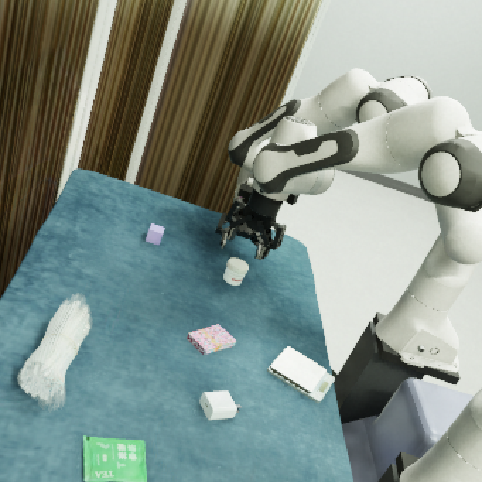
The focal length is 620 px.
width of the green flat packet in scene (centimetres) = 9.6
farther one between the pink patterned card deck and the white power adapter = pink patterned card deck
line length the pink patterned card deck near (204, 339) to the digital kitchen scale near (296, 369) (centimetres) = 20.6
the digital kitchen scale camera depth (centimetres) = 130.4
